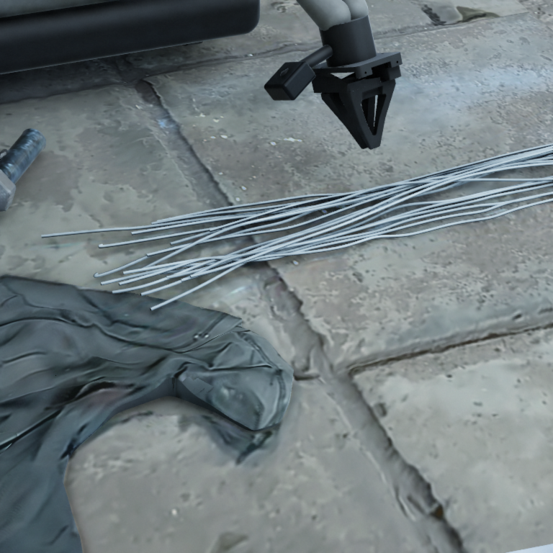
(1) please estimate depth for the silver wire seen at x=186, y=218
(in m) Number only.
Solution: 1.42
(2) Between the silver wire seen at x=186, y=218 and pixel x=335, y=213, how far is it, in m? Number only.
Solution: 0.17
(3) Would pixel x=120, y=345 be more than 0.6 m from the camera in this shot? Write 1 for yes and 0 for no.
Solution: 1
(4) Tell me the distance from the camera to pixel x=73, y=448. (in m) Number only.
Solution: 1.15
(5) How far away from the viewer does pixel x=218, y=362 sit, in m? Number only.
Solution: 1.22
